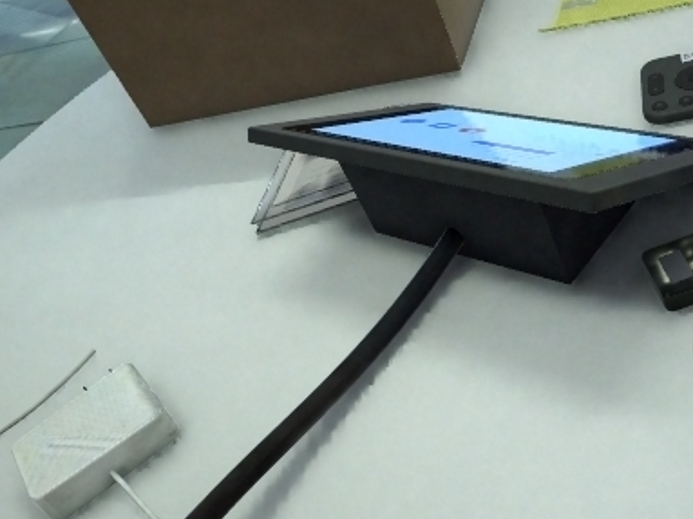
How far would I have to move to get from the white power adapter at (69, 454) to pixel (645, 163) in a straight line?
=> Around 40.9 cm.
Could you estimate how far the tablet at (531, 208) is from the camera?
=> Around 55.3 cm.
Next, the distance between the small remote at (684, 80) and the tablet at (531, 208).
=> Around 22.6 cm.
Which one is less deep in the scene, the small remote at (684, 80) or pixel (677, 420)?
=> Pixel (677, 420).
